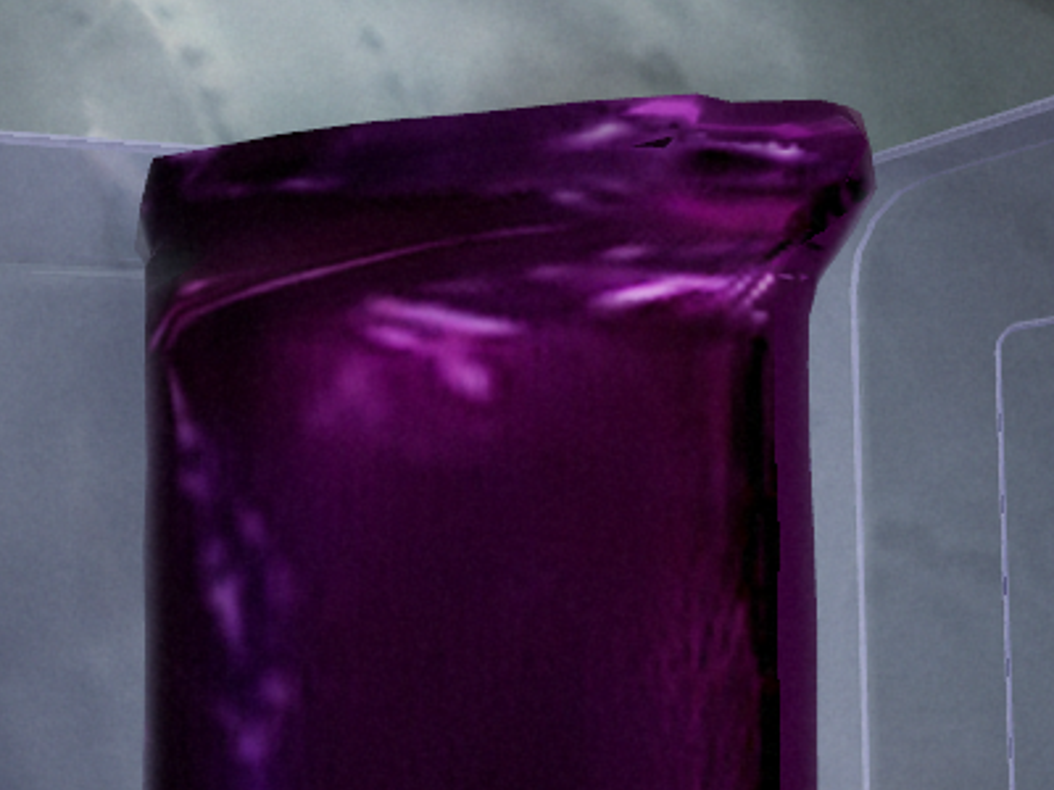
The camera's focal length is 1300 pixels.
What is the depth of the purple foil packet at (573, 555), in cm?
9.1
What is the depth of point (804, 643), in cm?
9.1
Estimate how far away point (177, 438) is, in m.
0.089
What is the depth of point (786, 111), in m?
0.095
